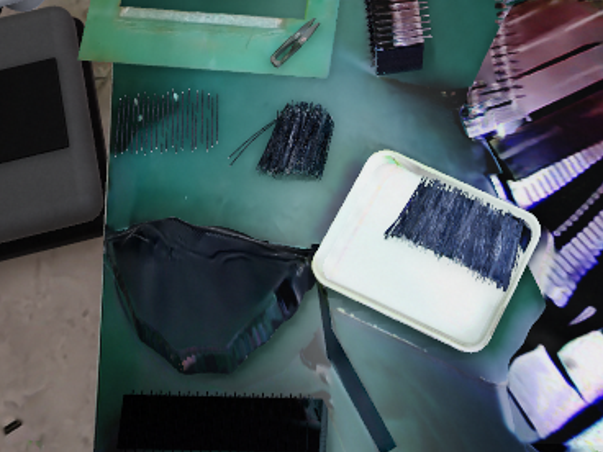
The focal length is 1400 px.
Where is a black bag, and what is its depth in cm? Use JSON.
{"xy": [218, 311], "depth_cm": 197.7}
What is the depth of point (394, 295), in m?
2.025
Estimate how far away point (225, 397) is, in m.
1.885
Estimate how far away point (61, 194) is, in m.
2.678
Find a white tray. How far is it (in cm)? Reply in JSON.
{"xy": [441, 316], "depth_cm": 201.1}
